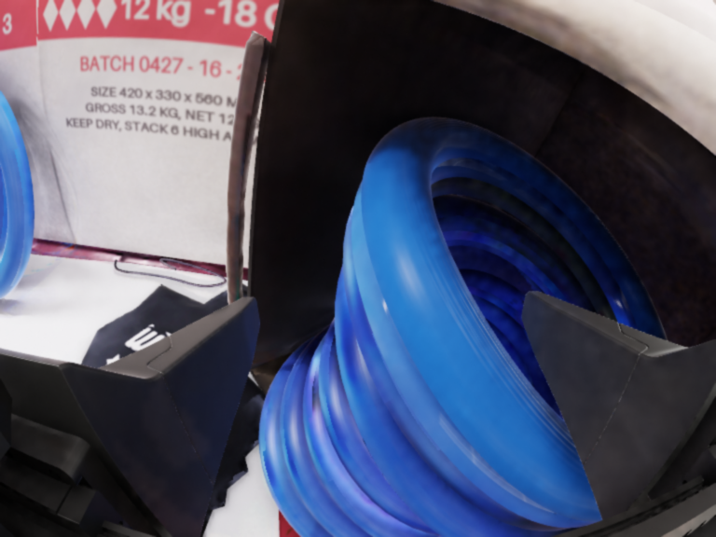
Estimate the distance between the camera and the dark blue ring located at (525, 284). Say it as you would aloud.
Three hundred eighty millimetres.
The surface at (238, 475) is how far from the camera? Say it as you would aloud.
Two hundred eighty-eight millimetres.
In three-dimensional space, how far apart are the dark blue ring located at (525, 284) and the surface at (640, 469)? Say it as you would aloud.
Three hundred fifty-four millimetres.
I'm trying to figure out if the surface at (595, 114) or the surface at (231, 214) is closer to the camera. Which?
The surface at (231, 214).
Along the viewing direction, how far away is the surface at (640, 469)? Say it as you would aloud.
Fifty-two millimetres.
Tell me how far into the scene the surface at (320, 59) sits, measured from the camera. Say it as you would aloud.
One hundred fifty-three millimetres.
